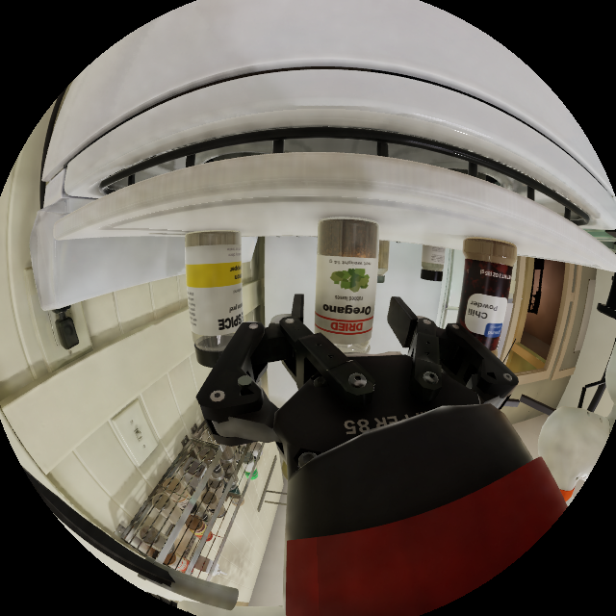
Estimate depth: the seasoning jar at (203, 263). Use meters. Just the number.
0.208
Estimate depth: the oregano jar at (340, 235). Use meters. Just the number.
0.129
In this photo, does the chili powder jar at (480, 321) lie less than 0.07 m from the point the shot was taken from? (yes/no)
No.
Estimate the true distance between the chili powder jar at (480, 321) and the seasoning jar at (203, 263). Use meters. Just the number.
0.252
Where along the depth axis is pixel (216, 271), counting from the camera? Use meters. Just the number.
0.214
Tell me how far into the scene pixel (185, 399) sits, measured from the camera. Use meters. Just the number.
0.431
From where this photo was taken, how far away is pixel (224, 93)? Use meters. Just the number.
0.069
